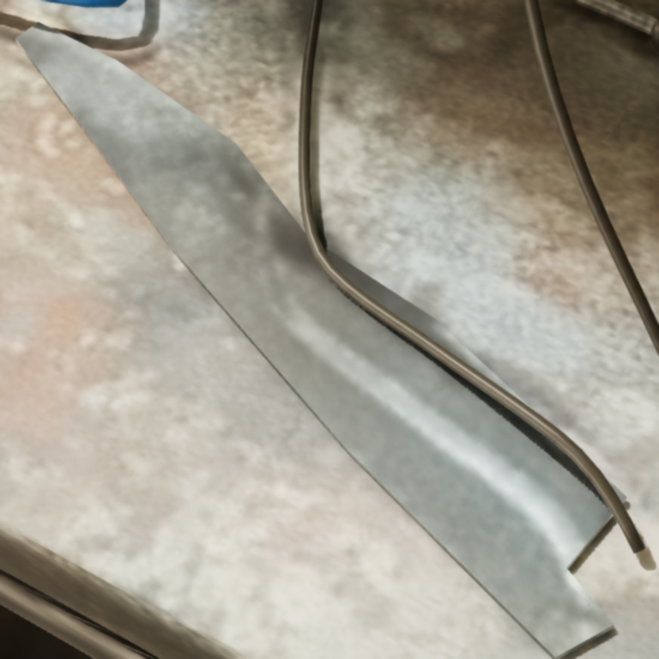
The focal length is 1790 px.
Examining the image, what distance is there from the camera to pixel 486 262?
1.376ft

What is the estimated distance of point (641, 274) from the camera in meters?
0.416

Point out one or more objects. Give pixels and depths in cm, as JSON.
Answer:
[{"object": "thin dark cord", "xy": [629, 535], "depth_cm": 37.6}]

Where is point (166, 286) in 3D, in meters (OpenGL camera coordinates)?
(-0.038, 0.010, -0.420)

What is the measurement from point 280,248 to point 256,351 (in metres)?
0.027

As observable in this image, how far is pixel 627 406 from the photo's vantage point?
398mm

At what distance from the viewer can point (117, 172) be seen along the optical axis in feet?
1.427

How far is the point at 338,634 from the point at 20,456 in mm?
83

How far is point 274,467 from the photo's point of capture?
39.5 centimetres

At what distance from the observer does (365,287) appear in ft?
1.361

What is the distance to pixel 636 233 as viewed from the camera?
0.421 metres

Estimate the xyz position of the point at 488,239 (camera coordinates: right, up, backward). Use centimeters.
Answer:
(3.8, 2.1, -42.3)

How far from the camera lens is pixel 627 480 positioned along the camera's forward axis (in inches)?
15.32

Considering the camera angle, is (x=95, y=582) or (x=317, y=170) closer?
(x=95, y=582)

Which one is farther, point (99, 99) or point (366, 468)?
point (99, 99)

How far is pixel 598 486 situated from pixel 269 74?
142mm

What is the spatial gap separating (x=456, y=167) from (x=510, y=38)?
43mm
